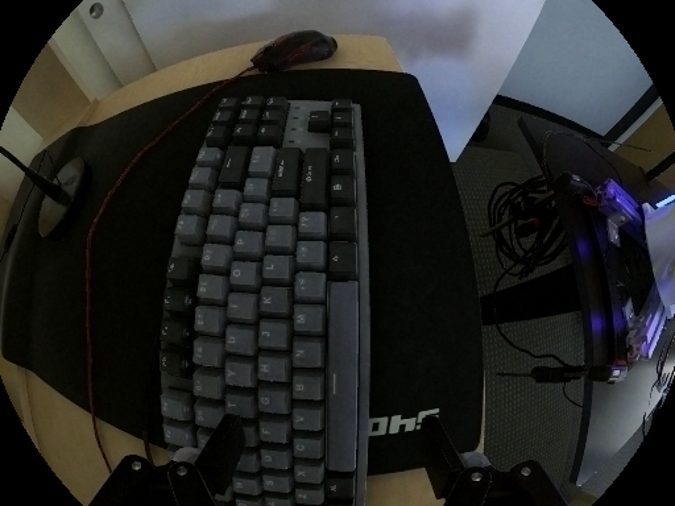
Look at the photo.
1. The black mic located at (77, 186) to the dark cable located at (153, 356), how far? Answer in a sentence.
The black mic located at (77, 186) and the dark cable located at (153, 356) are 23.8 cm apart.
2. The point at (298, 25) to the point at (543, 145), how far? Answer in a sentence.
The point at (298, 25) and the point at (543, 145) are 66.9 cm apart.
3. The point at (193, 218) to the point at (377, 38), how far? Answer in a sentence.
The point at (193, 218) and the point at (377, 38) are 38.9 cm apart.
